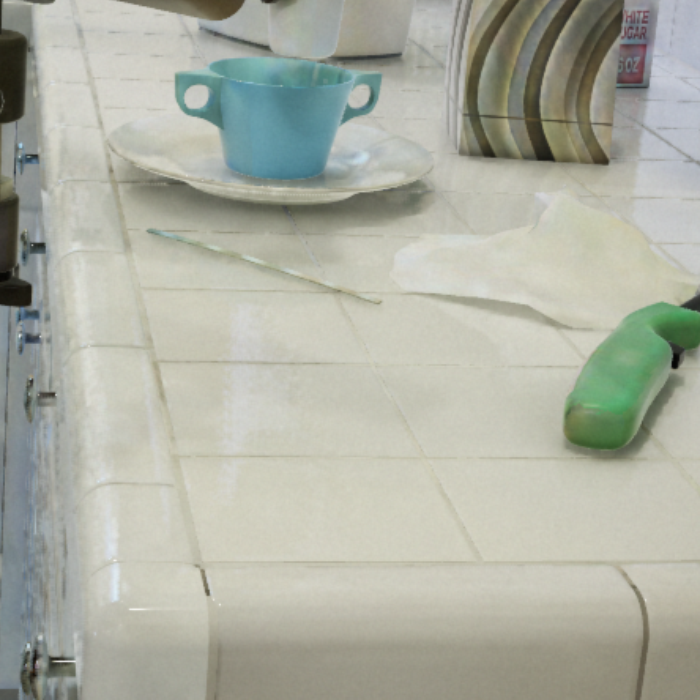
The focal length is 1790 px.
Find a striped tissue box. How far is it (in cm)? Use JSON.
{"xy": [527, 59], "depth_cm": 127.9}
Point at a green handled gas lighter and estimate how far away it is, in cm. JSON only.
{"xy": [607, 382], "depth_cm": 79.6}
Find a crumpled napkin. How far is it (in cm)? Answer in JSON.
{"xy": [604, 276], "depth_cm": 96.9}
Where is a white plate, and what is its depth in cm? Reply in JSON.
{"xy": [366, 169], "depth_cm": 119.9}
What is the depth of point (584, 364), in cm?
82.1
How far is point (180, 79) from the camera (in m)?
1.15
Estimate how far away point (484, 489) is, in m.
0.73
